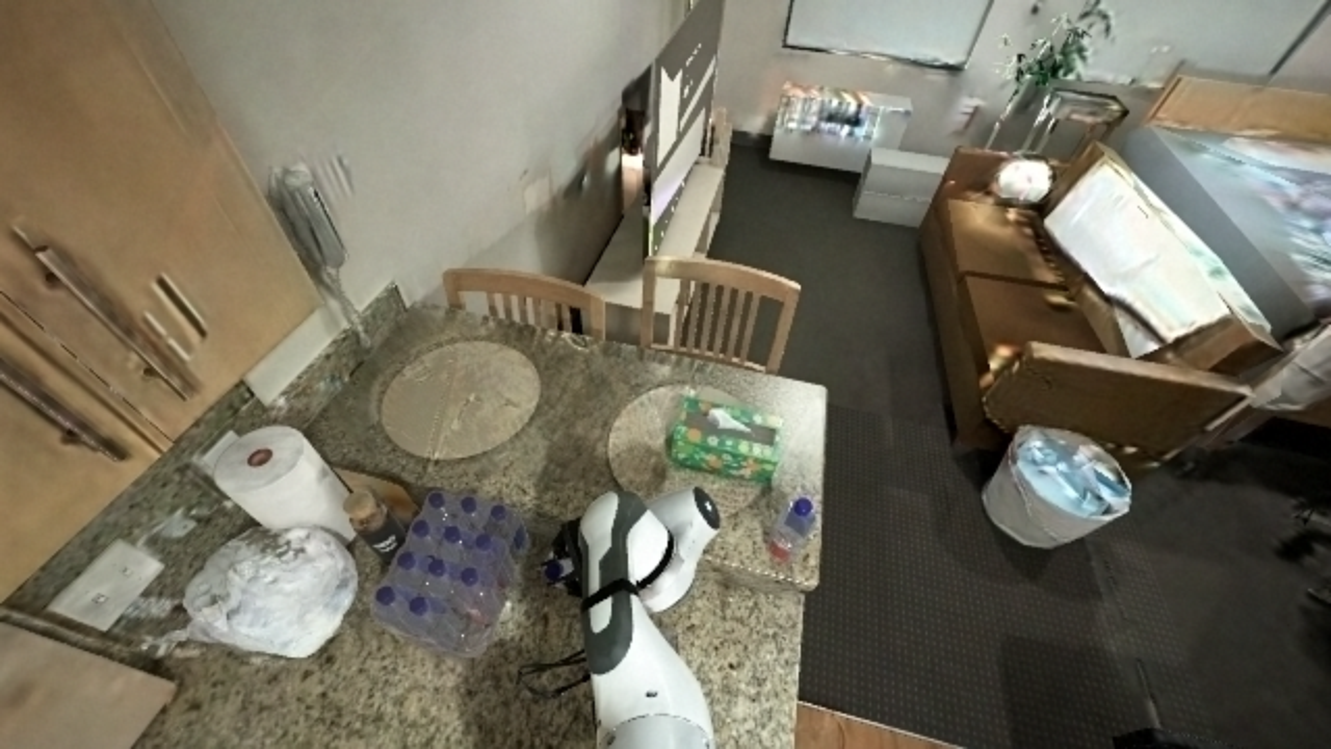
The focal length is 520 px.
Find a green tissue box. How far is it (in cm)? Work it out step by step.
Position in the image: (720, 456)
Edges: (676, 429), (779, 451)
Apparent size = sqrt((779 - 676)^2 + (451 - 429)^2) = 105 px
Real size ≈ 22.5 cm
Depth = focal length * real size / apparent size = 520 * 22.5 / 105 = 111.4 cm
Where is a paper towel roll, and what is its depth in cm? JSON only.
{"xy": [285, 473], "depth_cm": 93.3}
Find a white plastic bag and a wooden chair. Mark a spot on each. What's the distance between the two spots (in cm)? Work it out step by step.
White plastic bag: pixel (258, 608), depth ≈ 87.2 cm
Wooden chair: pixel (656, 267), depth ≈ 156.2 cm
Gap across the image ≈ 97.0 cm
Depth gap = 156.2 - 87.2 = 69.0 cm
Total distance = sqrt(gap across the image^2 + depth gap^2) = sqrt(97.0^2 + 69.0^2) = 119.0 cm
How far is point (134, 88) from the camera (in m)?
0.512
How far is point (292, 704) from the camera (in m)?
0.938
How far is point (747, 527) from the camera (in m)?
1.083
